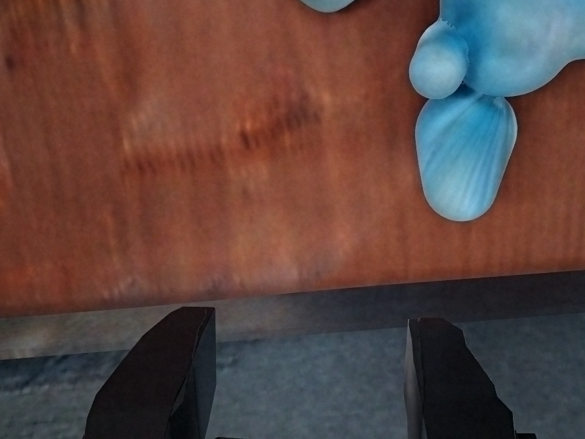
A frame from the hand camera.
[request] Between point (31, 409) and point (381, 411), which lies closer to the gripper fingers?
Options: point (381, 411) | point (31, 409)
[reply] point (381, 411)
[request] Along the tool's pointing axis, how far past the tip is point (369, 67)?
Options: 24.3cm | 5.1cm | 11.1cm
[reply] 5.1cm
[request] is point (369, 67) on the gripper's right side
Options: No | Yes
[reply] Yes
